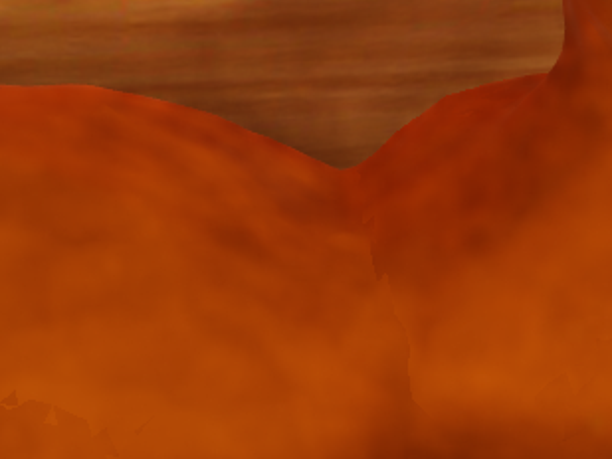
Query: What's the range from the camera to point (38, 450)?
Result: 7.1 centimeters.
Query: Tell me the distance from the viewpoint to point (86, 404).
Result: 7.1 centimeters.
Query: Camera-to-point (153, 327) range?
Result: 7.3 centimeters.
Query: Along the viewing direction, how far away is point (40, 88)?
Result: 8.2 centimeters.
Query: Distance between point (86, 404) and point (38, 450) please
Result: 0.3 centimeters.
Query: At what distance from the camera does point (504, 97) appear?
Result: 8.4 centimeters.
